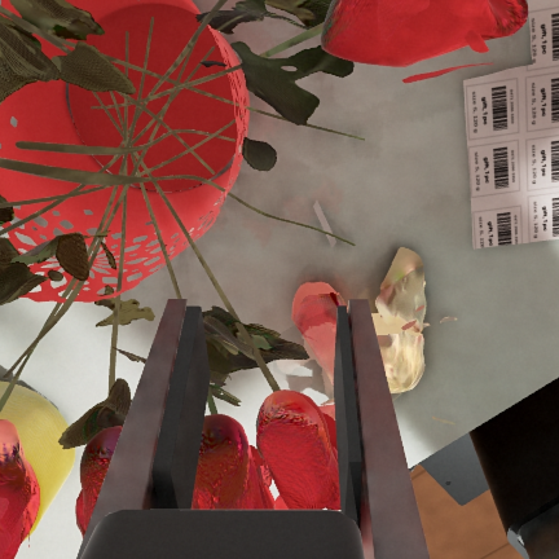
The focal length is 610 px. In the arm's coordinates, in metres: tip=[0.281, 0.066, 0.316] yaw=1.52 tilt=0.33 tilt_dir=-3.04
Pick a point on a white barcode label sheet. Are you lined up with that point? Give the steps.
White barcode label sheet: pixel (558, 148)
Spot straight below the gripper: (311, 149)
Offset right in the image ≈ 0.165 m
Offset up in the image ≈ 0.003 m
Image right, in the arm's axes = (cos(yaw), sin(yaw)) = (cos(1.52), sin(1.52)) = (0.051, 0.999)
Image up, in the arm's axes = (-sin(yaw), cos(yaw)) = (-0.999, 0.051)
Move = offset right × image right + offset up × image up = 0.165 × (0.051, 0.999) + 0.003 × (-0.999, 0.051) = (0.005, 0.165) m
New position = tip + move = (0.281, 0.066) + (0.005, 0.165) = (0.286, 0.231) m
Length of the move = √(0.005² + 0.165²) = 0.165 m
Lined up (within 0.02 m)? 0.165 ≥ 0.02, so no
